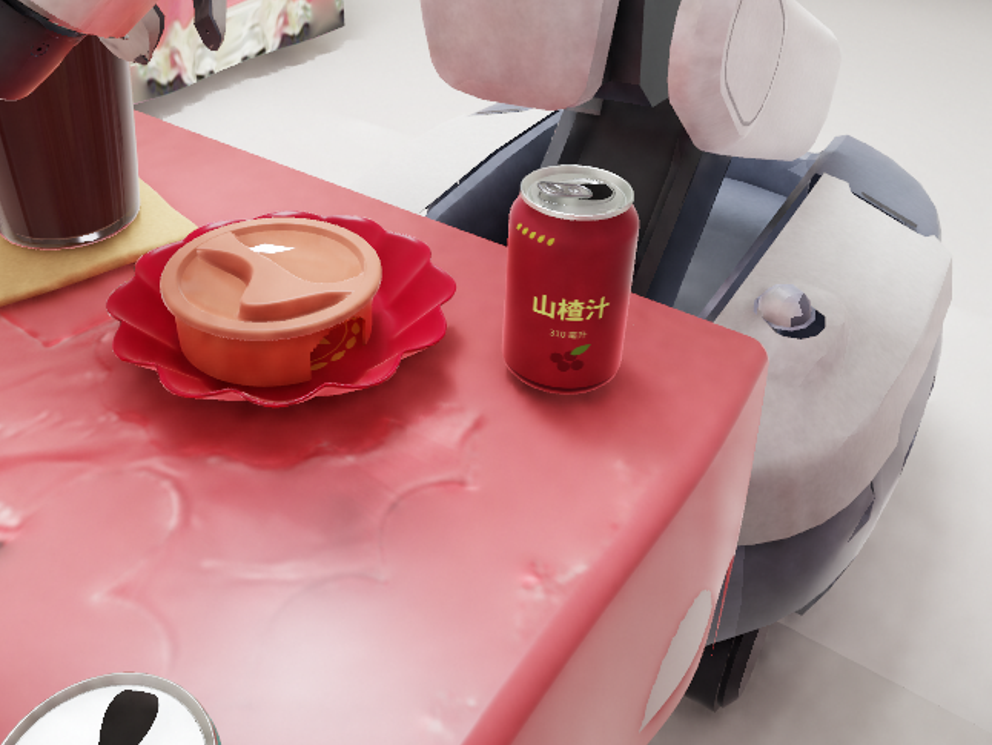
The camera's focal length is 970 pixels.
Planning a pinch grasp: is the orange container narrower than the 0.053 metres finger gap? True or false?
false
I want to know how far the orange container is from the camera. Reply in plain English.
Approximately 0.575 metres.
